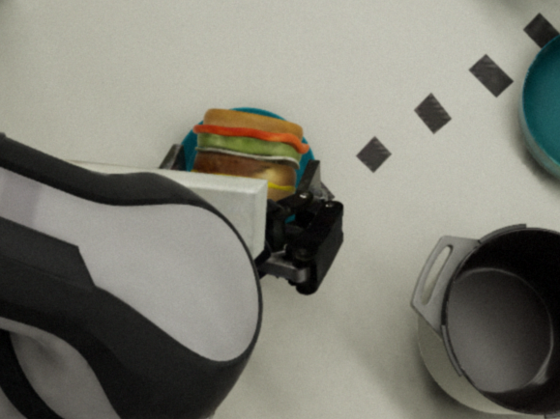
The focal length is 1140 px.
Input: I want the one farther from the camera, the surface at (47, 358) or the surface at (151, 2).
Output: The more distant is the surface at (151, 2).
Input: I want the one farther from the camera, the surface at (44, 391) or the surface at (406, 159).
Output: The more distant is the surface at (406, 159).
Input: I want the one farther from the camera, the black pot located at (497, 337) or the surface at (144, 350).
Output: The more distant is the black pot located at (497, 337).
Input: The surface at (545, 187) — depth?
Output: Around 30.9 in.
Input: How far is the surface at (534, 191) from me, looking through this camera?
Output: Estimated at 30.9 in.
Input: Please determine how far apart the black pot located at (497, 337) and the surface at (151, 2) are.
Output: Somewhere around 13.2 in.
Input: what's the real distance the surface at (144, 350) to the surface at (44, 391)
Output: approx 2.0 in
